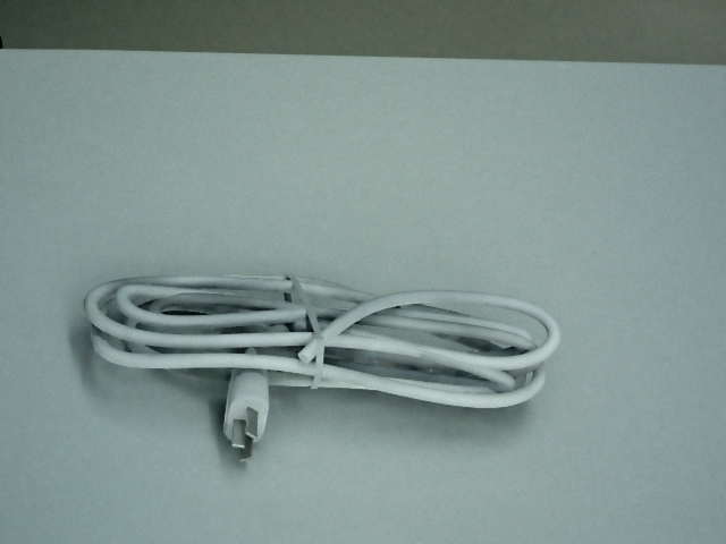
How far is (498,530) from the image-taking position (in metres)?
0.946

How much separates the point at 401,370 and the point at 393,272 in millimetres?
104

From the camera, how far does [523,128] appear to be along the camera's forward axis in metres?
1.183

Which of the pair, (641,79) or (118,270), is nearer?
(118,270)

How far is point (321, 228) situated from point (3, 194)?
0.554 ft

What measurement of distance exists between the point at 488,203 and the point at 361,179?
0.236ft

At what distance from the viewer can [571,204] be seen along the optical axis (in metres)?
1.137

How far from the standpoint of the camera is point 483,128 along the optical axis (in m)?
1.176

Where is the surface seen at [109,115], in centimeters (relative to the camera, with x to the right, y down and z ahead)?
(-14.1, -8.8, 112.6)

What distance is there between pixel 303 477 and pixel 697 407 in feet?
0.710

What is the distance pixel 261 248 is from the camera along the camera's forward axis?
1.065m

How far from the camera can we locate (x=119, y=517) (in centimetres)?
91.3

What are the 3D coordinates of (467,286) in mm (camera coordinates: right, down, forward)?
(56, 8, 1071)

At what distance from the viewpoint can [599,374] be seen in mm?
1037

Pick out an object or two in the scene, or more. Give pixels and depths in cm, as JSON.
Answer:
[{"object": "white coiled cable", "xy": [397, 311], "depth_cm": 98.1}]

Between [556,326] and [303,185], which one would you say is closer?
[556,326]

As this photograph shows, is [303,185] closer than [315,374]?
No

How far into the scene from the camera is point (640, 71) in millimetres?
1247
